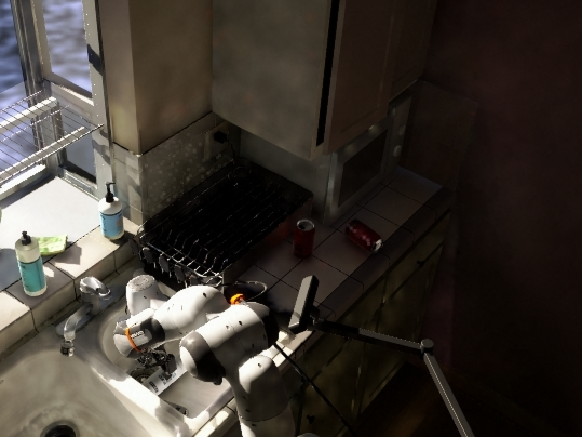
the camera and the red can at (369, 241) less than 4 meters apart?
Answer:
Yes.
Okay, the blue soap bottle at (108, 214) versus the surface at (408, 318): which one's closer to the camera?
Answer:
The blue soap bottle at (108, 214).
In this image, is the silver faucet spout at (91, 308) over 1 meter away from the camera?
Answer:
Yes.
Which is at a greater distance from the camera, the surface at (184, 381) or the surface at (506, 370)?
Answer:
The surface at (506, 370).
